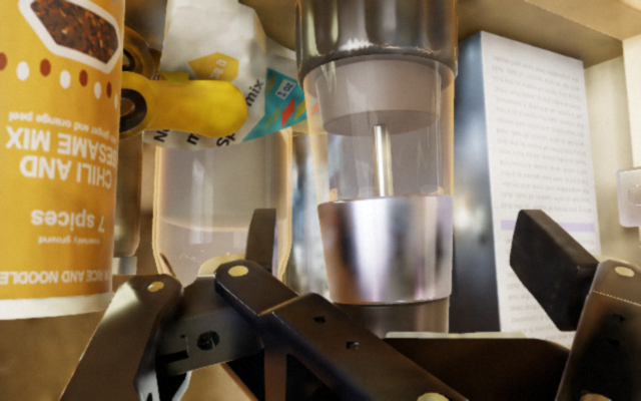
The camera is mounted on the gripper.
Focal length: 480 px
Operator: depth from camera for the surface at x=3, y=240
Give it in cm. Answer in JSON.
Robot: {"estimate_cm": 11.6}
Operator: depth from camera for the surface at x=12, y=139
Give it in cm. Answer in JSON.
Robot: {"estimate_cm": 11.9}
Operator: depth from camera for the surface at x=594, y=267
Give it in cm. Answer in JSON.
Robot: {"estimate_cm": 12.5}
Operator: depth from camera for the surface at x=371, y=393
Give it in cm. Answer in JSON.
Robot: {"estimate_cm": 7.4}
Operator: depth from camera for the surface at x=463, y=121
Give it in cm. Answer in JSON.
Robot: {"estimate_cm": 21.2}
